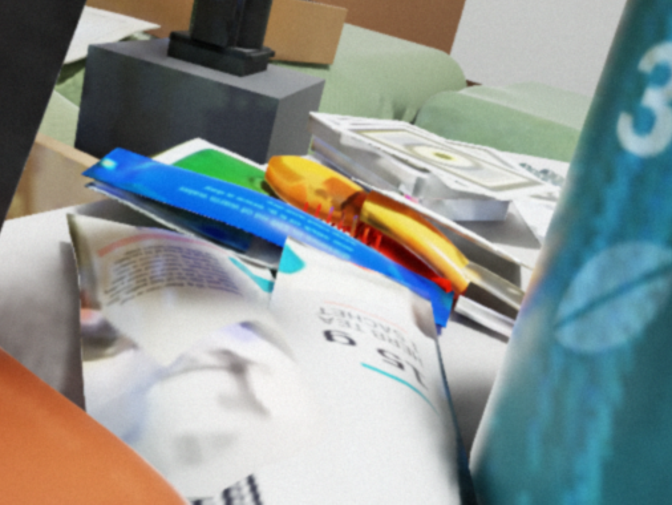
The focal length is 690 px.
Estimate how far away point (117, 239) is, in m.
0.162
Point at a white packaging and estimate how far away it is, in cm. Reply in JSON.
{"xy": [186, 316], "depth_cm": 11.6}
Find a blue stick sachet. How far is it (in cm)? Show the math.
Position in the image: (116, 172)
Edge pixels: (104, 155), (452, 302)
Apparent size = sqrt((452 - 104)^2 + (302 - 155)^2) = 378 px
Actual size ≈ 11.1 cm
Depth = focal length * actual size / apparent size = 690 * 11.1 / 378 = 20.3 cm
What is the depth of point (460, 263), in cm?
20.1
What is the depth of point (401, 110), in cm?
139.1
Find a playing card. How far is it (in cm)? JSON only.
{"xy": [399, 145], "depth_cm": 29.6}
